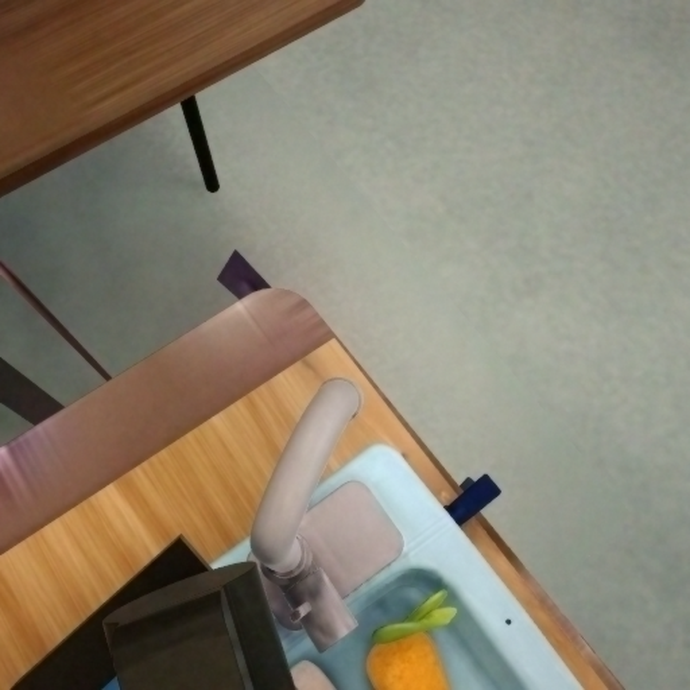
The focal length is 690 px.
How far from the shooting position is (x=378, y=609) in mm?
452

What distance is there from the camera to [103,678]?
0.934 feet

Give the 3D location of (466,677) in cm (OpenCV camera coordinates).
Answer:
(7.8, 21.1, 43.8)

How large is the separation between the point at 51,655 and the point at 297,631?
0.150m

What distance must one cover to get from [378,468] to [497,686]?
15.3 cm

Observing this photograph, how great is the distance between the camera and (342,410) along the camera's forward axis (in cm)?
28.5

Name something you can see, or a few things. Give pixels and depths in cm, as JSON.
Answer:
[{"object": "gray toy faucet spout", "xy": [329, 426], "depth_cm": 27.7}, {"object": "dark blue block", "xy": [484, 485], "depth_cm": 46.6}, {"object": "orange carrot", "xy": [406, 654], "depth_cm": 40.4}]

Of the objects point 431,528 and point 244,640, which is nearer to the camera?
point 244,640

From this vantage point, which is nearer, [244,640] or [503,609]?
[244,640]

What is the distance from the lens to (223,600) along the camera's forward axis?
22.2 centimetres

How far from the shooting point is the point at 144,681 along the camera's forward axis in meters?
0.207

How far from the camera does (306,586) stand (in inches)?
14.00

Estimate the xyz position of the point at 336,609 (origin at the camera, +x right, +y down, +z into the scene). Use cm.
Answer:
(-0.4, 13.6, 35.4)

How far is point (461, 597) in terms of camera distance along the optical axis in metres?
0.406

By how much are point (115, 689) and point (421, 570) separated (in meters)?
0.199

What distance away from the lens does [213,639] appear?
8.30 inches

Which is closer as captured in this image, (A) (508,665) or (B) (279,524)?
(B) (279,524)

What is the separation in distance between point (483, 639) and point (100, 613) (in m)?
0.226
